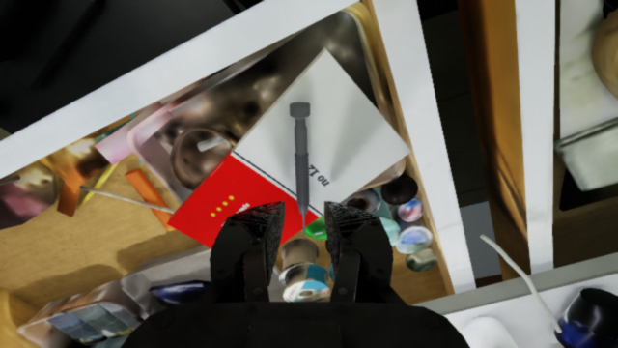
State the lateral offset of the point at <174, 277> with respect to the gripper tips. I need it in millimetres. left: 163 millimetres
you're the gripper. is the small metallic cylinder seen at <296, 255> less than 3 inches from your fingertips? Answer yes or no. no
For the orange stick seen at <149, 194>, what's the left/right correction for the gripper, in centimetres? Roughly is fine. left: 15 centimetres
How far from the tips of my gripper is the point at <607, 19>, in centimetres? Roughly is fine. 24 centimetres
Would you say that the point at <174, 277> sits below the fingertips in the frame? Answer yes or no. yes
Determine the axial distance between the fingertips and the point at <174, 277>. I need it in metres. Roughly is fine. 0.11 metres
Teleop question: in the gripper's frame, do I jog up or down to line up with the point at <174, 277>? down
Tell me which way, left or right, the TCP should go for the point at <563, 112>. right
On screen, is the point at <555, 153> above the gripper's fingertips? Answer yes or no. yes
